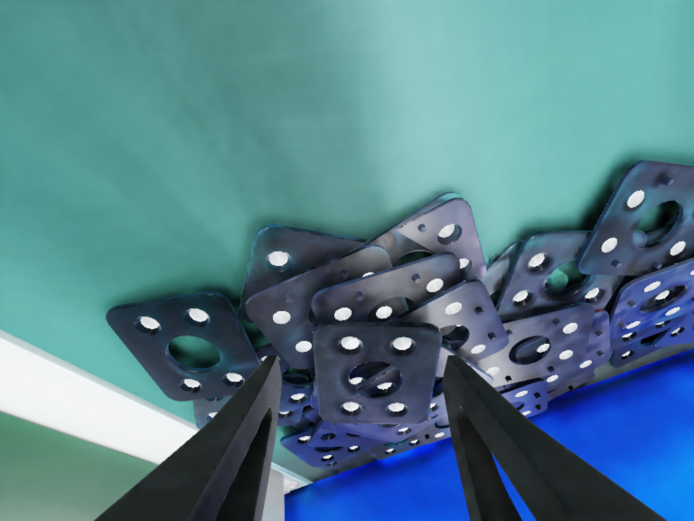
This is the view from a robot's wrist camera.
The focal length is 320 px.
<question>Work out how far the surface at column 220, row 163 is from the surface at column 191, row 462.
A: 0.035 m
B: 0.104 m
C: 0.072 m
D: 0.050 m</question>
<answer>C</answer>
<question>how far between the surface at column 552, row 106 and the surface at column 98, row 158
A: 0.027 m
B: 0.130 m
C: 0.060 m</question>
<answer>B</answer>
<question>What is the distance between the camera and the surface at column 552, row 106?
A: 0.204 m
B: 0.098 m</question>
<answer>B</answer>
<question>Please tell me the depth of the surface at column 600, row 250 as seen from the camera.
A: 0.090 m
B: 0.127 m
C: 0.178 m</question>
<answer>B</answer>
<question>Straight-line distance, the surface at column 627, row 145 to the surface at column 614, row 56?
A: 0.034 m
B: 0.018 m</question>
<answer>A</answer>
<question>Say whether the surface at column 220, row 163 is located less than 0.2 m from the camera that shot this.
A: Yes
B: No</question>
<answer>A</answer>
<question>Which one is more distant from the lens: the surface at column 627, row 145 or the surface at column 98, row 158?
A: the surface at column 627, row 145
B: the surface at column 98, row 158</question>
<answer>A</answer>
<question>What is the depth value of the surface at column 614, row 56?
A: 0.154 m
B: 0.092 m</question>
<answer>B</answer>
